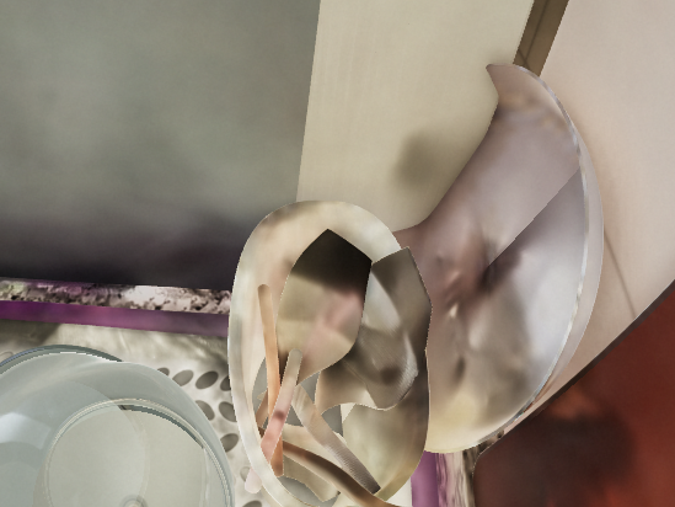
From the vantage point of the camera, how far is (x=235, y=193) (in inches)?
13.83

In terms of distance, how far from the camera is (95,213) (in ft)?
1.18

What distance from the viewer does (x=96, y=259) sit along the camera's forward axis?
1.322 feet

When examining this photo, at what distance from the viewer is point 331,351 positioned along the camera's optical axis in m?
0.33

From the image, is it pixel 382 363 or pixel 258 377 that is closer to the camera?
pixel 382 363

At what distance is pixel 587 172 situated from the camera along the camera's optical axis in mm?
214

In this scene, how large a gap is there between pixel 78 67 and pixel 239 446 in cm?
26.2

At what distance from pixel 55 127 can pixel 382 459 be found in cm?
27.3

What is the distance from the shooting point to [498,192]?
0.32 m

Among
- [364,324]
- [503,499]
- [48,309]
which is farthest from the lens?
[48,309]

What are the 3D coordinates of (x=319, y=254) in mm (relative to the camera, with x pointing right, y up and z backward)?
(-11, 0, -335)

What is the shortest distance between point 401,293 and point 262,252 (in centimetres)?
8.3

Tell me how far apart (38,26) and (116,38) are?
4.4 centimetres

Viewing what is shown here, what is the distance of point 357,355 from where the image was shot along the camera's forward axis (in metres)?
0.32

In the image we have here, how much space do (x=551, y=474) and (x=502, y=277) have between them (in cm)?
11.8

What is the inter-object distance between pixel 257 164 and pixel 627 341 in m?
0.23

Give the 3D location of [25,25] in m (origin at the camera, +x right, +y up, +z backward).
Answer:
(-0.161, 0.120, -0.238)

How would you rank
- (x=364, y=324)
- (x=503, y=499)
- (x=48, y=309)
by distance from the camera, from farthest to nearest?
1. (x=48, y=309)
2. (x=364, y=324)
3. (x=503, y=499)

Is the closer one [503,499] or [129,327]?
[503,499]

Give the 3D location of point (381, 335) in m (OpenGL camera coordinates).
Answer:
(0.025, -0.045, -0.301)

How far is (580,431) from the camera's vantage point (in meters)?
0.21

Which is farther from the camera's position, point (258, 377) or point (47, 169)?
point (258, 377)

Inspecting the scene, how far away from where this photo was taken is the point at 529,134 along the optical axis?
296 millimetres
